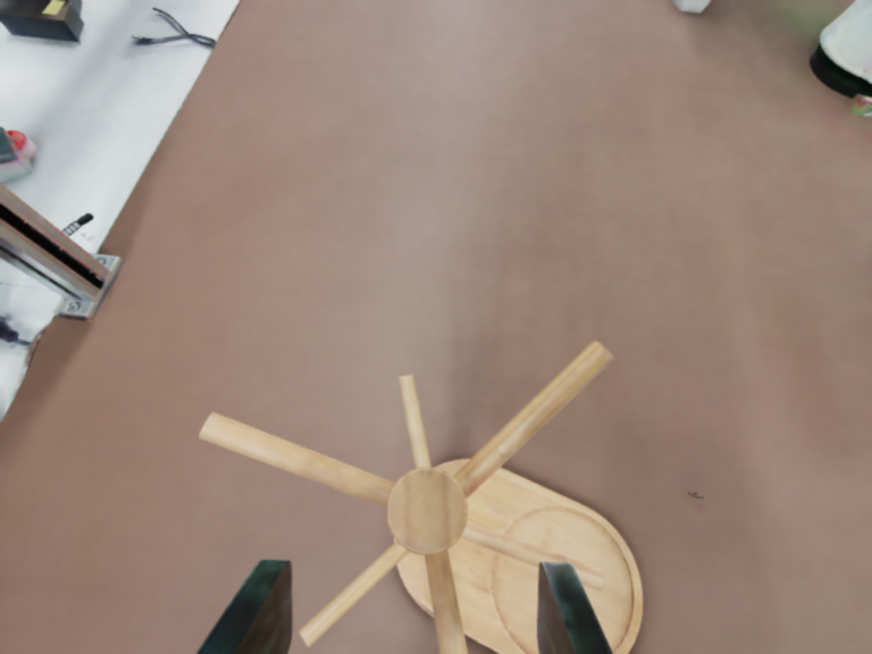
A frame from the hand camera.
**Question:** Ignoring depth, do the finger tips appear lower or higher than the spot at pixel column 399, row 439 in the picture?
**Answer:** Lower

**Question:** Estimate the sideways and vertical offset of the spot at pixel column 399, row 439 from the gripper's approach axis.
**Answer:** Left by 3.2 centimetres, down by 7.8 centimetres

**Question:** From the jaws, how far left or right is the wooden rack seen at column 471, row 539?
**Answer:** Right by 2.5 centimetres

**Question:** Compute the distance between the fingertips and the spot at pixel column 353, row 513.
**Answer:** 32.1 centimetres

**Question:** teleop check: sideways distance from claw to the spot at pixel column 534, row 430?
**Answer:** Right by 4.0 centimetres

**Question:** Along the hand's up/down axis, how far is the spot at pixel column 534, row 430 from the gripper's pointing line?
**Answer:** Up by 2.1 centimetres

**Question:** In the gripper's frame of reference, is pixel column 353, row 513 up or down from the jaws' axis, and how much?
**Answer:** Down by 13.6 centimetres

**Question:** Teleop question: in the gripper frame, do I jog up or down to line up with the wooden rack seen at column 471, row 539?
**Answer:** Down

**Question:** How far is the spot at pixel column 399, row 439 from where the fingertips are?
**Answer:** 32.6 centimetres

